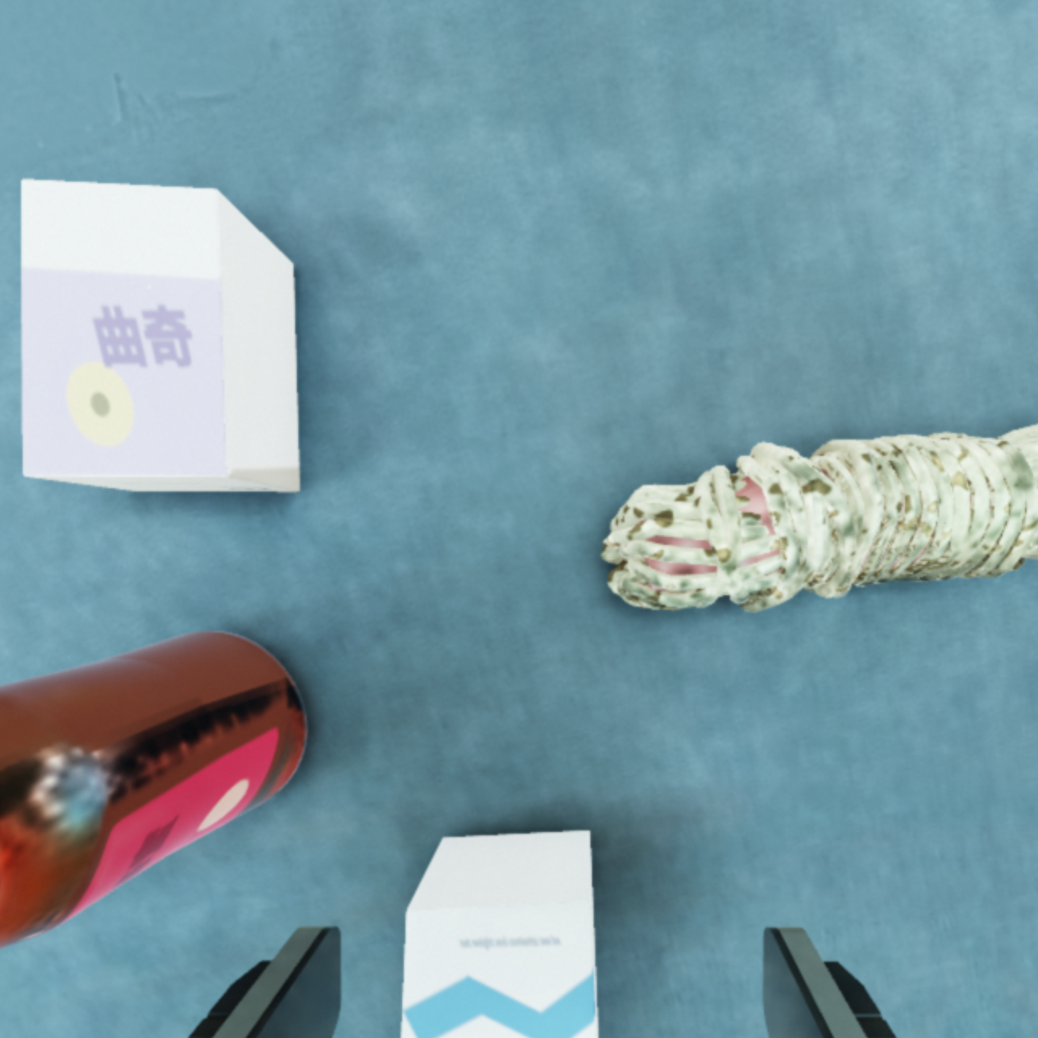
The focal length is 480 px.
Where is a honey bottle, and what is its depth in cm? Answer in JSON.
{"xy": [49, 836], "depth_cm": 10.1}
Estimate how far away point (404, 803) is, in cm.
18.6
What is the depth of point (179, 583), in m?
0.184
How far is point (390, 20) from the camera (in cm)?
18.0
